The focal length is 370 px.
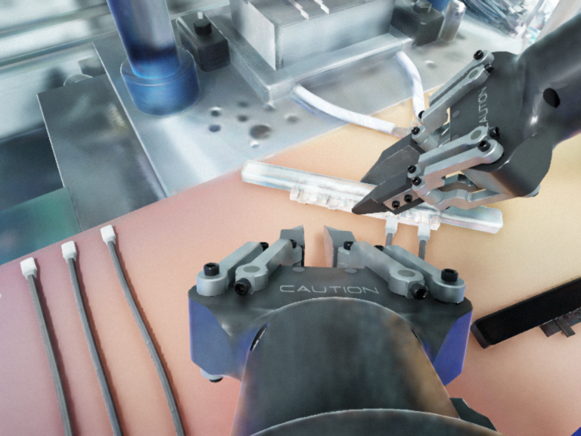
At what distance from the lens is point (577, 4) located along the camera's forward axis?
1.079 feet

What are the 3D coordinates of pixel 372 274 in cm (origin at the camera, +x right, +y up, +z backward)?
(3.1, -2.1, -13.8)

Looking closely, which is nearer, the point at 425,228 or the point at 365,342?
the point at 365,342

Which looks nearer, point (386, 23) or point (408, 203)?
point (408, 203)

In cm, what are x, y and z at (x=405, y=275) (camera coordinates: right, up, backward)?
(3.8, -1.9, -12.1)

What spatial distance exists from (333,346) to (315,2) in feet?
1.241

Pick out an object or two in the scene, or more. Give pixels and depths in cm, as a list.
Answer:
- dark grey wire (41, 319): 22.5 cm
- whitish bar (281, 178): 28.3 cm

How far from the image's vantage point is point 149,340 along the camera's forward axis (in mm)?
218

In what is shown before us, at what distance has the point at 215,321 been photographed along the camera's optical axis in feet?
0.356

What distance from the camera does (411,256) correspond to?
138 mm

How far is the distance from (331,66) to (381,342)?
0.348 meters

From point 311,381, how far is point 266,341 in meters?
0.024

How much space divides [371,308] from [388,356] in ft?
0.062

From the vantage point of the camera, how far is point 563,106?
160 mm

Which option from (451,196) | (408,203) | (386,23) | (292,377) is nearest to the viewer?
(292,377)

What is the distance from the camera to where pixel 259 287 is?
120mm

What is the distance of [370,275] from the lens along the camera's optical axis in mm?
137

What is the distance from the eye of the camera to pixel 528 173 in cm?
16.9
